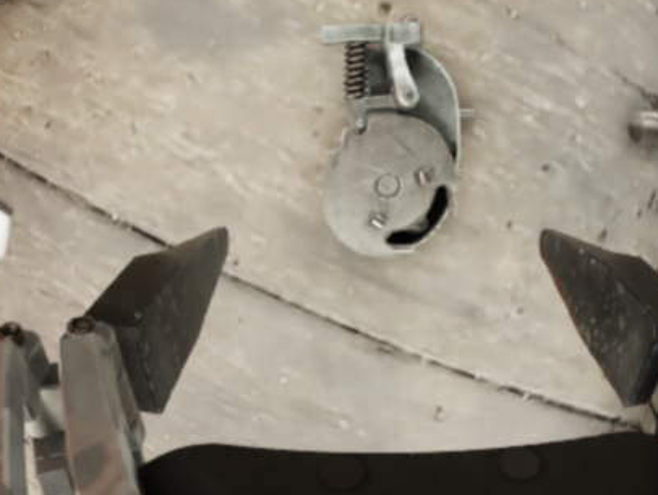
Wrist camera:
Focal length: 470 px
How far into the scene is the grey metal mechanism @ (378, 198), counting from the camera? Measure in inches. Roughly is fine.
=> 7 inches
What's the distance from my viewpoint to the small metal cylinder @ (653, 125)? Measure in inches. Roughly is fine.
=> 8 inches
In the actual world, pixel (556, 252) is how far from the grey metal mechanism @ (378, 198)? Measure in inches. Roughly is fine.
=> 3 inches
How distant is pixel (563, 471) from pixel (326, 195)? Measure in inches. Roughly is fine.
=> 6 inches
